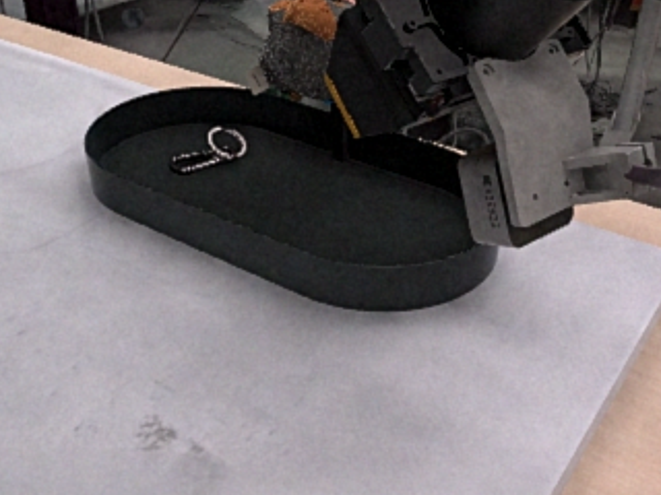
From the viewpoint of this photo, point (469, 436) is 0.372 meters away.
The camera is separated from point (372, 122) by 0.372 meters.
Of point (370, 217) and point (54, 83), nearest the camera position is point (370, 217).
